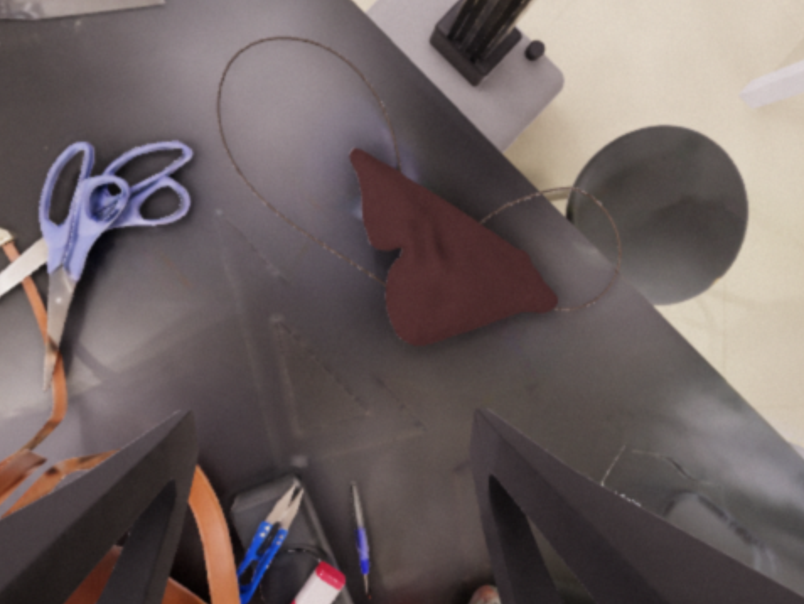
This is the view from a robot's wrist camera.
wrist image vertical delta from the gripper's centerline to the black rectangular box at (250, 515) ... down: 9.0 inches
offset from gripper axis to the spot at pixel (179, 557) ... left: 5.3 inches, down: 11.1 inches
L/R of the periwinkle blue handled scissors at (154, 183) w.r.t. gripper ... left
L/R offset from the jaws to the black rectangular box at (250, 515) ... left: 2.8 inches
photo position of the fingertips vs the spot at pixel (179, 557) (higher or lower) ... higher
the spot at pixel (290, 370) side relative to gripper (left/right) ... left
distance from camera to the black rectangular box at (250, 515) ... 13.8 inches
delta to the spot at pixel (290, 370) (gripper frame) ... left: 1.7 inches, down: 5.8 inches, forward: 9.0 inches
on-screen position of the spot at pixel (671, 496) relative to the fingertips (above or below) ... below
